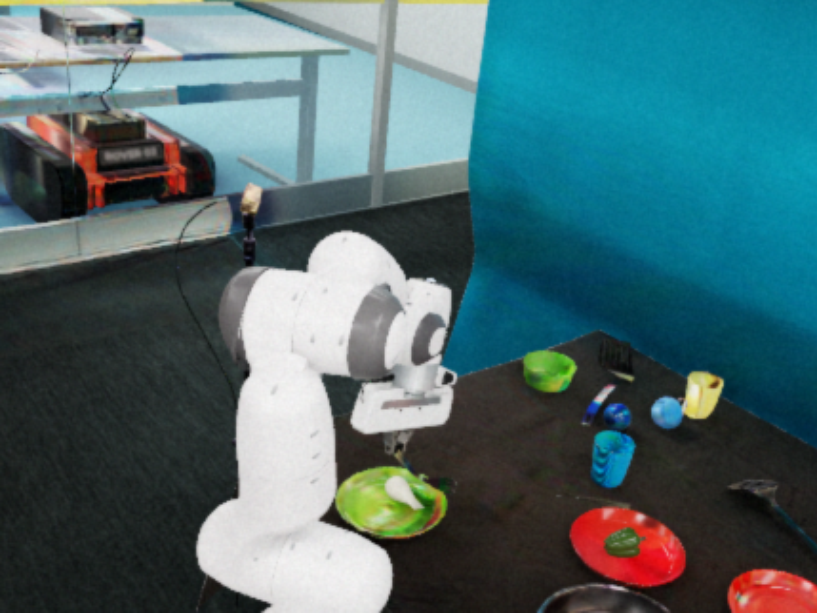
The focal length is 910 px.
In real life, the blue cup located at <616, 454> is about 0.3 ft long.
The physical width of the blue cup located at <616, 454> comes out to 0.2 ft.
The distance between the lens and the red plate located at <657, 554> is 5.0 ft.
